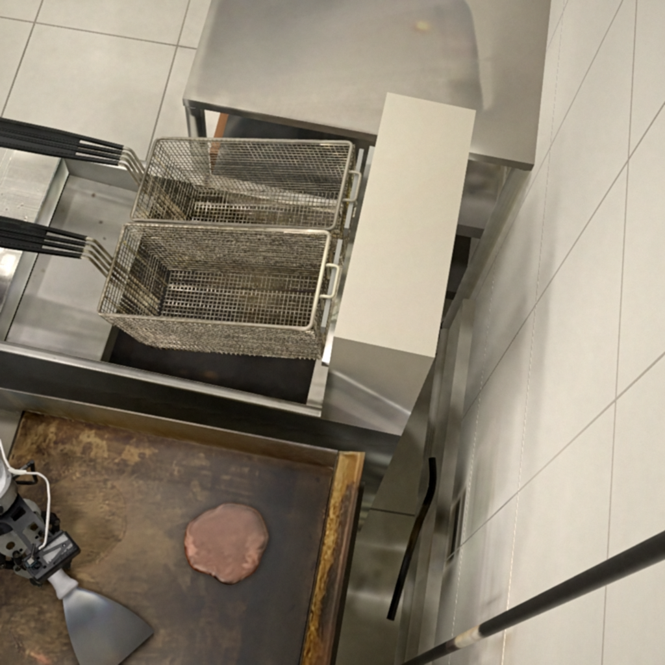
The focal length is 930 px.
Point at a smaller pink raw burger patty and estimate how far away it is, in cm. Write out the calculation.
Location: (225, 554)
Edges: (189, 522), (261, 557)
Size in the image = sqrt((261 - 189)^2 + (557 - 522)^2) = 80 px
True size: about 12.2 cm
Depth = focal length * true size / size in the image = 930 * 12.2 / 80 = 141.8 cm
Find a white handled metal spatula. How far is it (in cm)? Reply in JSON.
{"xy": [106, 629], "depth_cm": 133.5}
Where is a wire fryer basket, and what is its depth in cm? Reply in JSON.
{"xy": [30, 240], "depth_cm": 134.8}
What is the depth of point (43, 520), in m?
1.29
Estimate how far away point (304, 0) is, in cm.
187.5
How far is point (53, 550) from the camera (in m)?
1.21
